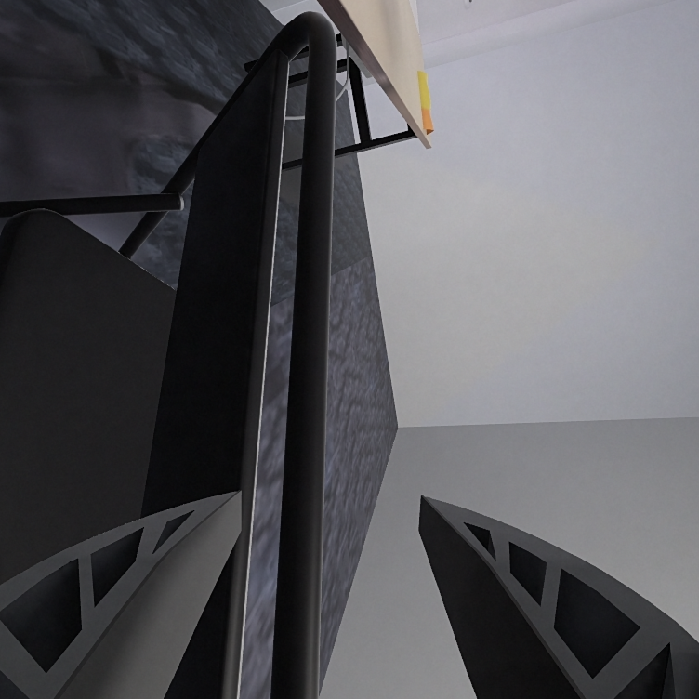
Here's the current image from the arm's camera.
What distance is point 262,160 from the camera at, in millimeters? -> 263 mm
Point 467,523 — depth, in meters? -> 0.093 m
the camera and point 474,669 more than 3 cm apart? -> Yes
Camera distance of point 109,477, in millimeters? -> 460 mm
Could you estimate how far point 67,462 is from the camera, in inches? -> 16.3 in
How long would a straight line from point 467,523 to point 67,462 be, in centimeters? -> 44.9 cm
